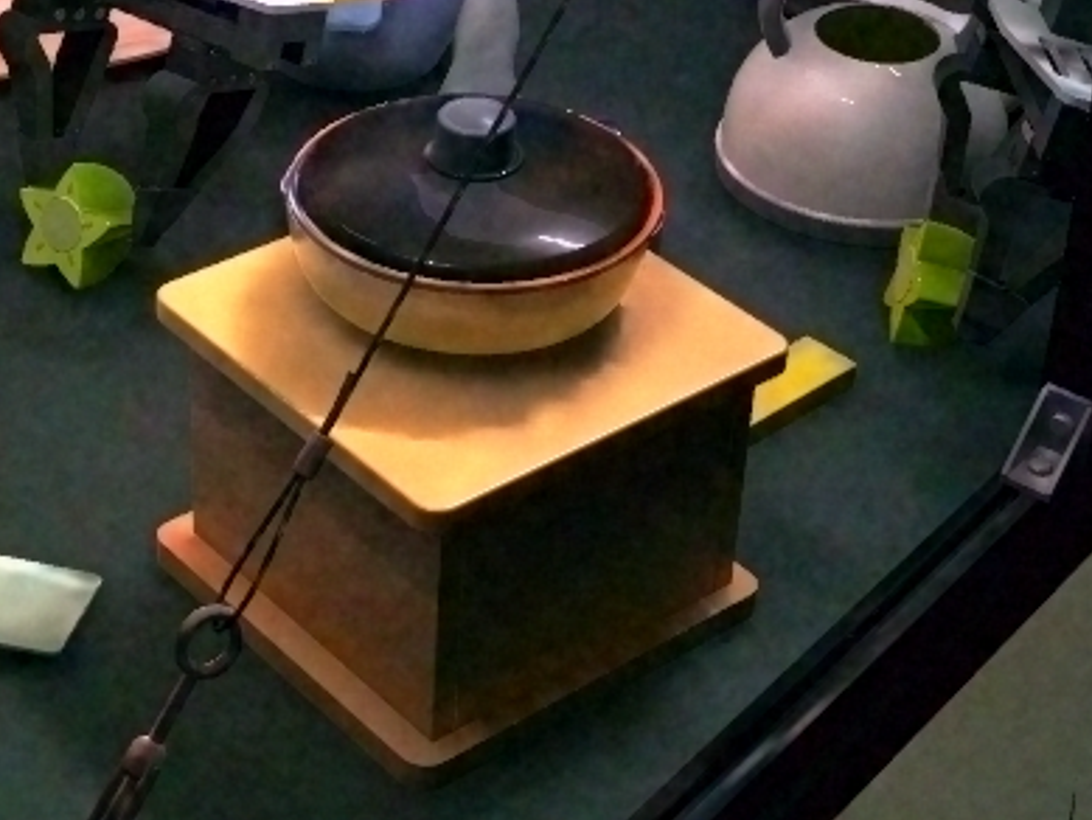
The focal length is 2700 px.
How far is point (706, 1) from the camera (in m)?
1.312
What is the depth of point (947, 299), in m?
1.041
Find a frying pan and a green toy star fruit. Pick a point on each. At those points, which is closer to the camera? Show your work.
Frying pan: pixel (515, 321), depth ≈ 82.9 cm
Green toy star fruit: pixel (94, 212), depth ≈ 107.1 cm
Comparison: 82.9 < 107.1
Answer: frying pan
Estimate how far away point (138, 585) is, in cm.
92.7
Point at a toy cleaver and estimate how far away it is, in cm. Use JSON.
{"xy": [9, 591], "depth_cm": 91.4}
